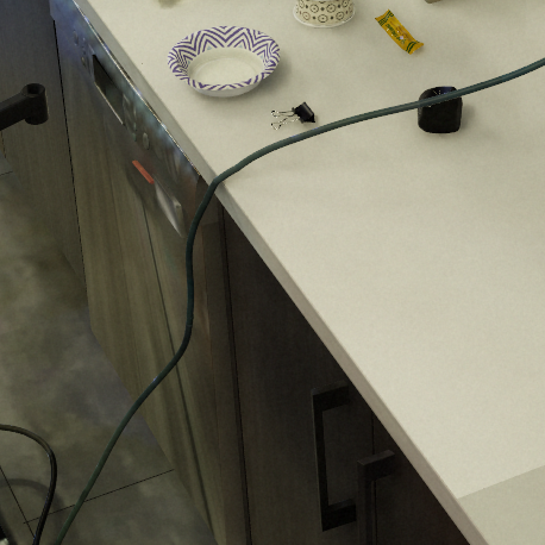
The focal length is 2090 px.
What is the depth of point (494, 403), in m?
2.290
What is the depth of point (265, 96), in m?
2.793
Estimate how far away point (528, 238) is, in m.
2.530
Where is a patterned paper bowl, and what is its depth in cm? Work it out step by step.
Pixel: (198, 61)
Edges: (168, 61), (278, 61)
Size in the image = 278 - 168 = 110 px
Physical size ~ 14.8 cm
Depth = focal length * physical size / size in the image = 2090 * 14.8 / 110 = 281.2 cm
